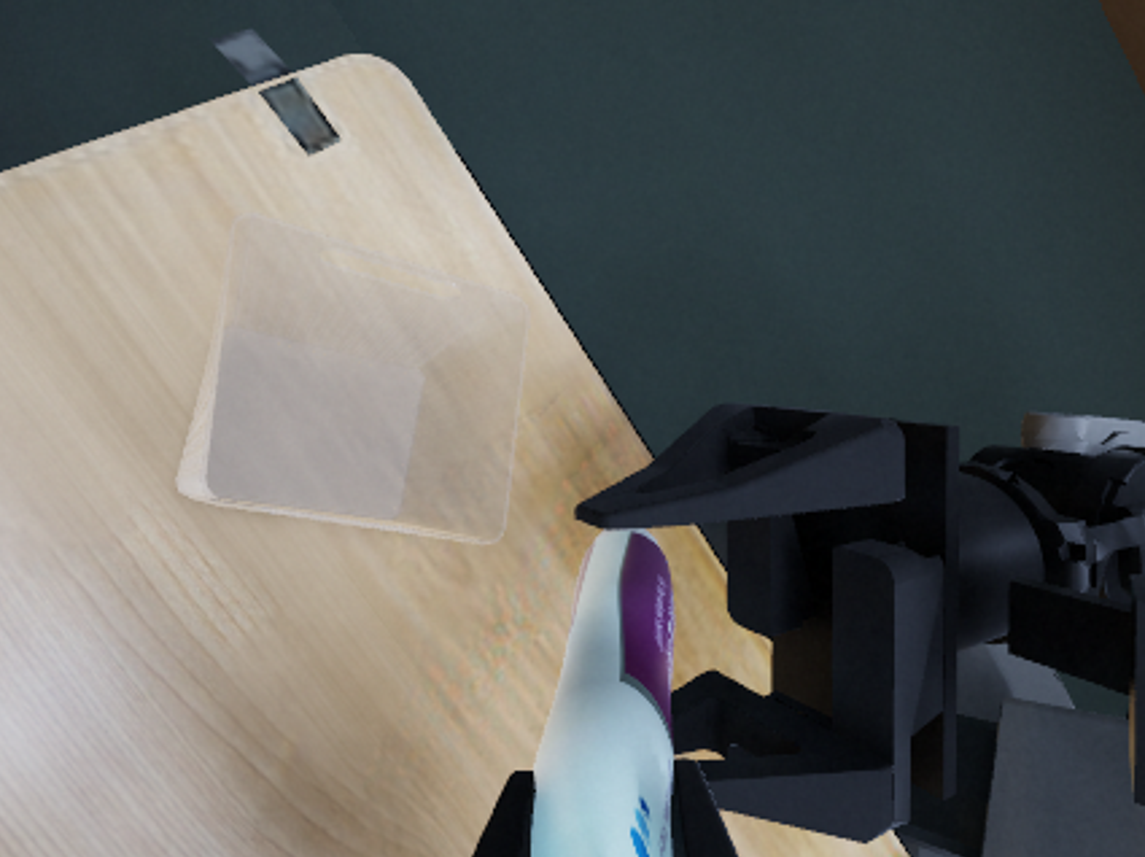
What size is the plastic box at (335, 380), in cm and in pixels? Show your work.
Actual size ≈ 11.0 cm
Opposite edges: (207, 353), (516, 419)
Size in pixels = √((516 - 207)² + (419 - 353)²) = 316 px
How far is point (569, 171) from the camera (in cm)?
121.3
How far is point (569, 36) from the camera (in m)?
1.271
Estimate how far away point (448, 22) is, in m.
1.144
